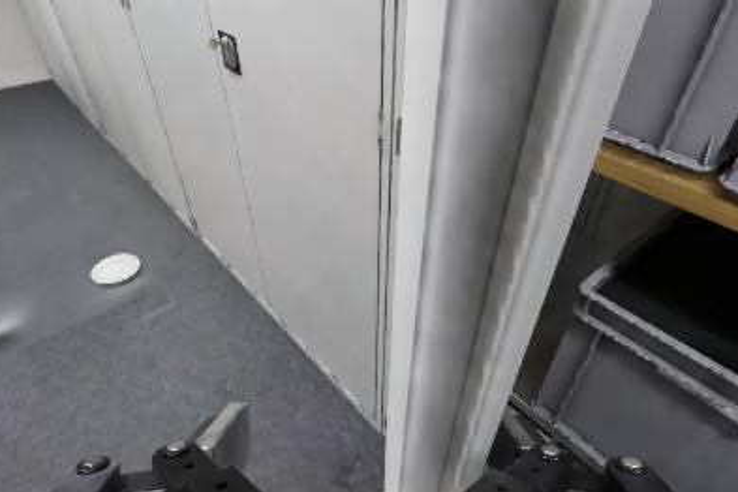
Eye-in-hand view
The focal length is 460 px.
The side-to-side move that centers the gripper on the spot at (436, 464) is 1 in right.
Measured from the camera, the spot at (436, 464) is 8 in away.
From the wrist cam's viewpoint, getting the tool on the spot at (436, 464) means going down.
